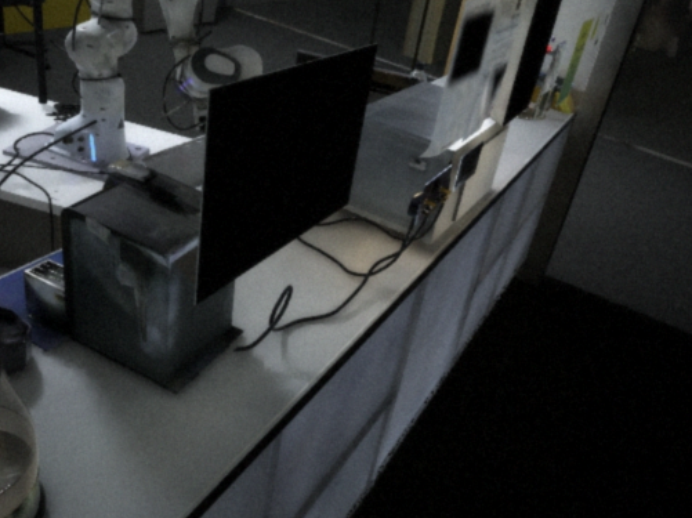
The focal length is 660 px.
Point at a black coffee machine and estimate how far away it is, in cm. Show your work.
Position in the image: (165, 341)
Edges: (60, 226), (231, 315)
Span in the image = √((231 − 60)² + (315 − 226)²) = 193 px
Real span ≈ 30.1 cm
Depth = focal length × real span ÷ span in the image = 660 × 30.1 ÷ 193 = 102.9 cm
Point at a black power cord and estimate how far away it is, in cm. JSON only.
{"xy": [303, 319], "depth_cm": 120.7}
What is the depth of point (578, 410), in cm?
252.0
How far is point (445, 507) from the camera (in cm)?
201.2
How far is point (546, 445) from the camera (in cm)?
232.7
